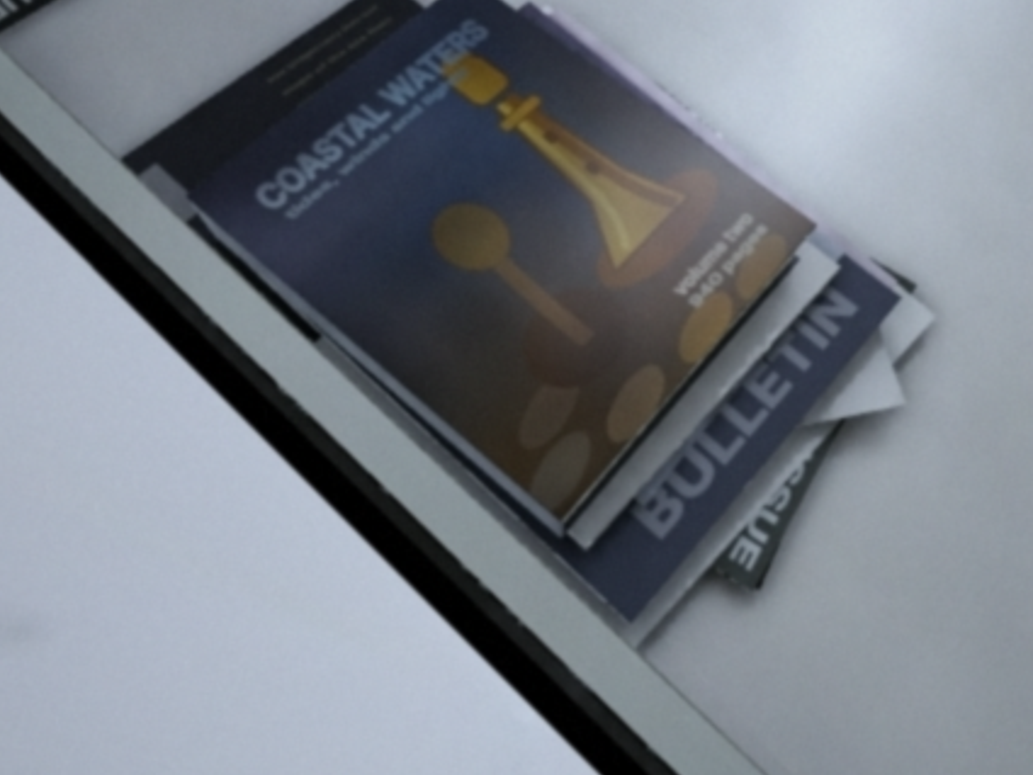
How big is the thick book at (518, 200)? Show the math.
Actual span ≈ 19.4 cm
Edge pixels: (370, 371), (619, 84)
Span in pixels = √((619 - 370)² + (371 - 84)²) = 380 px
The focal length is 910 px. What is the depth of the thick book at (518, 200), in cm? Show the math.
Depth = focal length × actual span / span in pixels = 910 × 19.4 / 380 = 46.5 cm
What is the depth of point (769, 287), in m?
0.477
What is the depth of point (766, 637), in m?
0.451
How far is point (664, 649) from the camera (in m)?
0.444
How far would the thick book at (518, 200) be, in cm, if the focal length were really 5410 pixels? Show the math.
Depth = focal length × actual span / span in pixels = 5410 × 19.4 / 380 = 276.2 cm
